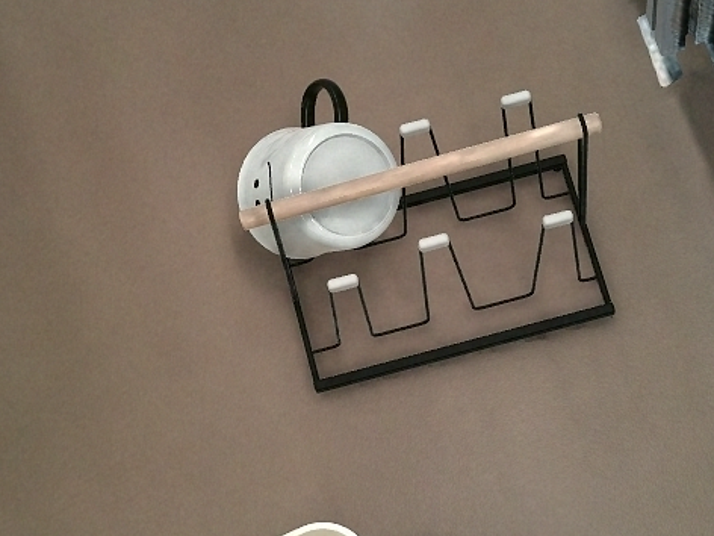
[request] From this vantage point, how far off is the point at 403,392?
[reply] 1.54 m
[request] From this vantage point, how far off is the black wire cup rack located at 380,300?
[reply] 1.57 m
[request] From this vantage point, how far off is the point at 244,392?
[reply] 1.55 m
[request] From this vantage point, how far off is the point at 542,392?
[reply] 1.54 m
